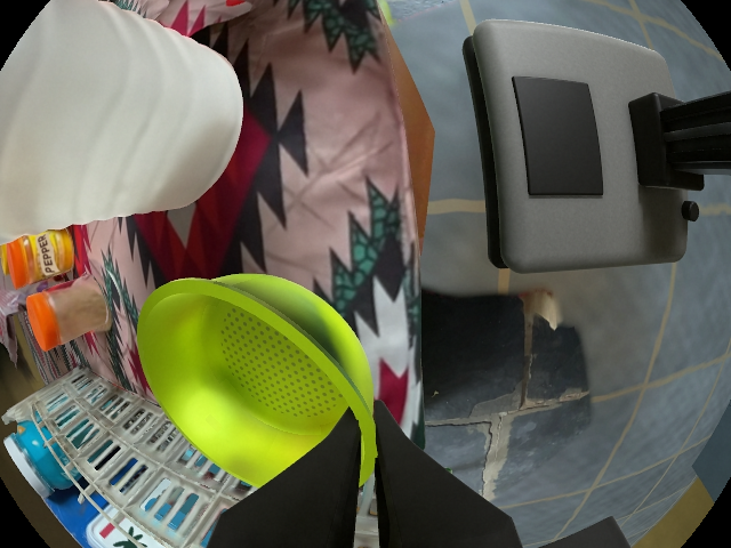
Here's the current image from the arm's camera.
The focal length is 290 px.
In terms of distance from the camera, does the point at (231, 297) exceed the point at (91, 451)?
no
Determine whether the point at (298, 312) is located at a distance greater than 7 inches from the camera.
no
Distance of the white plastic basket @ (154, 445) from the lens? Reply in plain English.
Seen from the camera, the white plastic basket @ (154, 445) lies at a depth of 6 inches.
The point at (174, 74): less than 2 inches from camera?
no
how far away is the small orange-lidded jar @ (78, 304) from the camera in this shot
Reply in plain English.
From the lens, the small orange-lidded jar @ (78, 304) is about 6 inches away.
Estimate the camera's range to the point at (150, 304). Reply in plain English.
In camera coordinates, the point at (150, 304) has a depth of 4 inches.
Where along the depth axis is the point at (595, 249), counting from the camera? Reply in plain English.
The scene depth at the point at (595, 249) is 15 inches.
